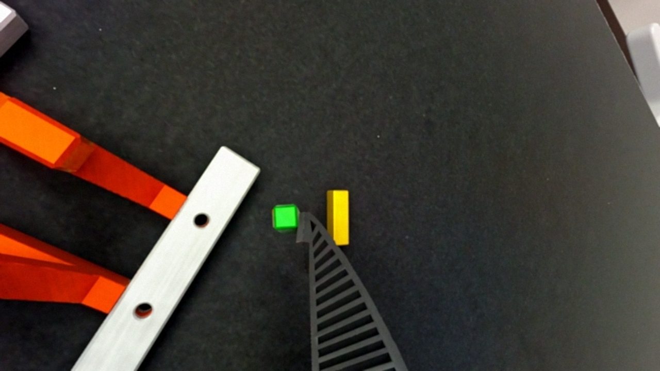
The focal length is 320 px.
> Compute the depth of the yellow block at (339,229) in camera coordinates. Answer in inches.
5.9
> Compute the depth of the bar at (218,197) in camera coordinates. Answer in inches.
4.9
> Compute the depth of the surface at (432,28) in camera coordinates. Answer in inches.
7.6
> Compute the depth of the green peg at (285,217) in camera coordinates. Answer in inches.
3.9
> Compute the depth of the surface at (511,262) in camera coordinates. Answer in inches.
8.4
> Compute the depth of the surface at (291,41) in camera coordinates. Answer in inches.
6.0
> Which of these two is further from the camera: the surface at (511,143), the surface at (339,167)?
surface at (511,143)
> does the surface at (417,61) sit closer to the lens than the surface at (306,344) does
no
